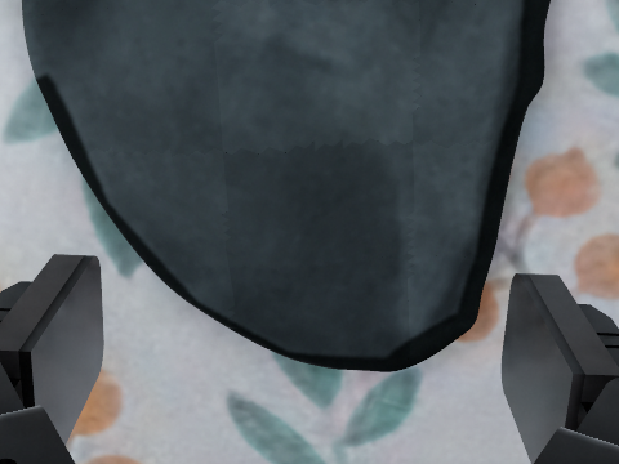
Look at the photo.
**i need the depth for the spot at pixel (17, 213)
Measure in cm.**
The depth is 25.2cm.

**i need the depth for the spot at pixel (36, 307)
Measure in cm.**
The depth is 12.9cm.

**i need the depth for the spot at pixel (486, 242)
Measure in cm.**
The depth is 24.8cm.

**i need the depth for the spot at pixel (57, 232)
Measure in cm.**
The depth is 25.4cm.

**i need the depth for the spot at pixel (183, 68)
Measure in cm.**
The depth is 22.6cm.

